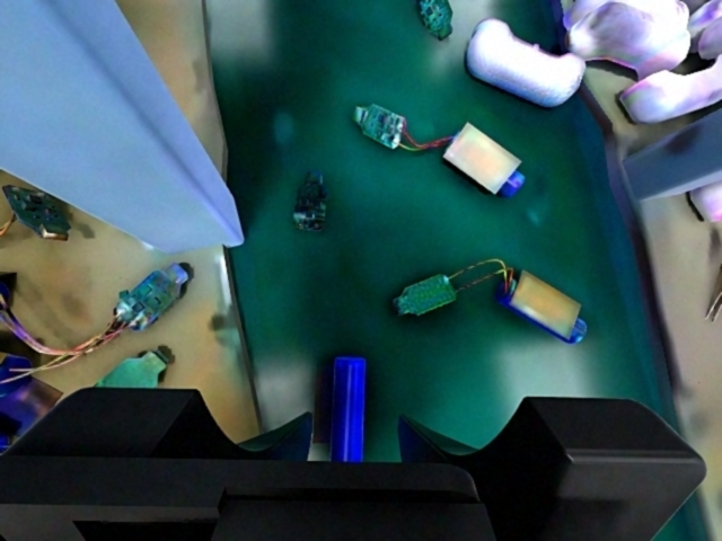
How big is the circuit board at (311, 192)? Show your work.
True size ≈ 4.1 cm
Edge pixels: (307, 229), (314, 171)
Size in the image = √((314 − 307)² + (229 − 171)²) = 58 px
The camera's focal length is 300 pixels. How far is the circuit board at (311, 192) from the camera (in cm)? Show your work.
Distance from the camera = focal length × true size / size in the image = 300 × 4.1 / 58 = 21.2 cm
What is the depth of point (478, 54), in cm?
22.2
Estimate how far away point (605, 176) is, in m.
0.245
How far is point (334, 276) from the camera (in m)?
0.200
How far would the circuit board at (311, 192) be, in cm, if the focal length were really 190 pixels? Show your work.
Distance from the camera = focal length × true size / size in the image = 190 × 4.1 / 58 = 13.4 cm
